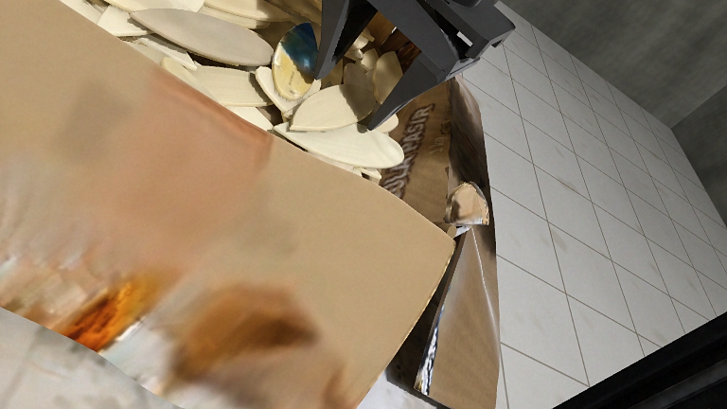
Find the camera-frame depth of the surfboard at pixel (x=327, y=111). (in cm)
39.5 cm

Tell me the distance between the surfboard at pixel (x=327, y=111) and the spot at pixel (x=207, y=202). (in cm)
18.0 cm

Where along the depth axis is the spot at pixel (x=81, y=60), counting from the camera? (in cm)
21.1 cm

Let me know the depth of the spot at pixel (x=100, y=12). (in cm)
36.2 cm

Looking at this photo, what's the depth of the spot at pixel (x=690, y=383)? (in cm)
52.9 cm

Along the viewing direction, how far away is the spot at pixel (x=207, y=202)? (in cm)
22.9 cm

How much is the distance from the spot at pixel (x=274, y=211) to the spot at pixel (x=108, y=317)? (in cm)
7.4 cm

